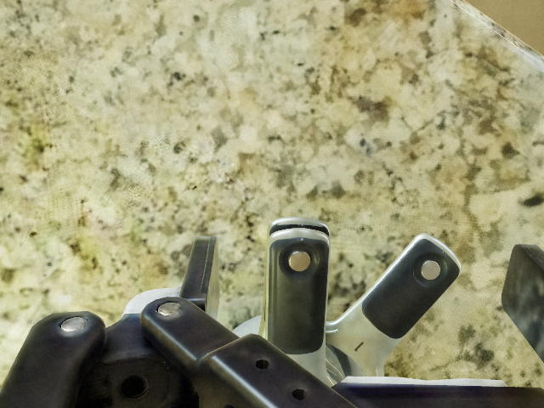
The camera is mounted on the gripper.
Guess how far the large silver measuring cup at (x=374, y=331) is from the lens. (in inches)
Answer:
Looks like 9.0 inches.
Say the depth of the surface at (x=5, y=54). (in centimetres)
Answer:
It's 25.7 centimetres away.
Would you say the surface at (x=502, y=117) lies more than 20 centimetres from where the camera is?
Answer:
Yep
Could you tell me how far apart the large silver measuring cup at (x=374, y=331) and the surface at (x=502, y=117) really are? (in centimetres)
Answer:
About 13.1 centimetres apart.
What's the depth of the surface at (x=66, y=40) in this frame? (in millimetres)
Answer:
It's roughly 258 millimetres from the lens.
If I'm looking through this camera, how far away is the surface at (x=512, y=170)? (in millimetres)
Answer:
Close to 273 millimetres.
